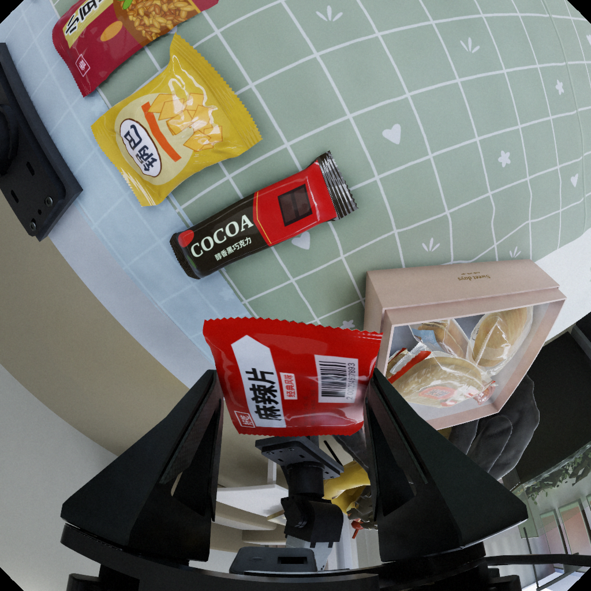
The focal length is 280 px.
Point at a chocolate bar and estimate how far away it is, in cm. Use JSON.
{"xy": [317, 205], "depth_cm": 18.1}
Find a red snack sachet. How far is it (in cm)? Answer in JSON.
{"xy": [289, 366], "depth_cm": 9.4}
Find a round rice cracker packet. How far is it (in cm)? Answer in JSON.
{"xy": [456, 376], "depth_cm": 19.2}
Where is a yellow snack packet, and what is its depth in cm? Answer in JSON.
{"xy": [168, 111], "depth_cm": 12.5}
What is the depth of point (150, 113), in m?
0.124
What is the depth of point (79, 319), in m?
1.253
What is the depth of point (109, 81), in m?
0.128
